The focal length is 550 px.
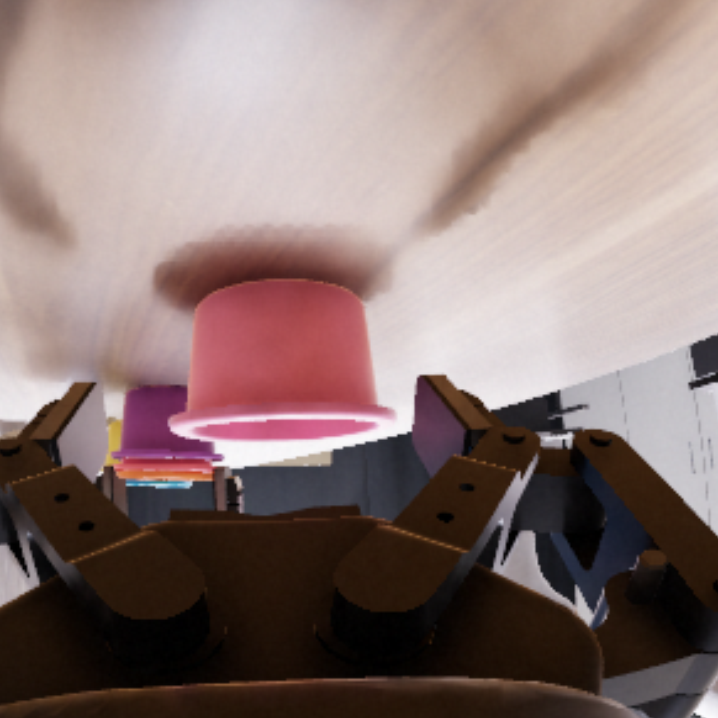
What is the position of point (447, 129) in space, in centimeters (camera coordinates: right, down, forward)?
(1.8, -4.3, 9.9)

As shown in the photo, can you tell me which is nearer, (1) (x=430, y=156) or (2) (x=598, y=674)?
(2) (x=598, y=674)

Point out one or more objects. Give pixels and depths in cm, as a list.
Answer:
- pink cup (292, 354): 15.3 cm

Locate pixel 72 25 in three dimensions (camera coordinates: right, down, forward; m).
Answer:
(-0.041, -0.048, 0.062)

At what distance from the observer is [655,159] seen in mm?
114

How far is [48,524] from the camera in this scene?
66 millimetres

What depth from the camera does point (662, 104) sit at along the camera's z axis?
3.69 inches

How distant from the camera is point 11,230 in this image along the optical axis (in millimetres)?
117

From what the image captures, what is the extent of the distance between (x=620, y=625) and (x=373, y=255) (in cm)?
11.4

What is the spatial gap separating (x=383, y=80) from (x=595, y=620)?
0.09m

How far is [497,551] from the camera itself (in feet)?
0.29

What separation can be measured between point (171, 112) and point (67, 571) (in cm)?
7.6

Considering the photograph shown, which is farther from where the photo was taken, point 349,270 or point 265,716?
point 349,270

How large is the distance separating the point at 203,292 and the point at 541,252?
107 millimetres

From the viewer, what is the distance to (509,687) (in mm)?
30

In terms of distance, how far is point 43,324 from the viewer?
0.19 metres

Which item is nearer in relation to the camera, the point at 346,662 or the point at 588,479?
the point at 346,662

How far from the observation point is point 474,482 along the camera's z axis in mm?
85
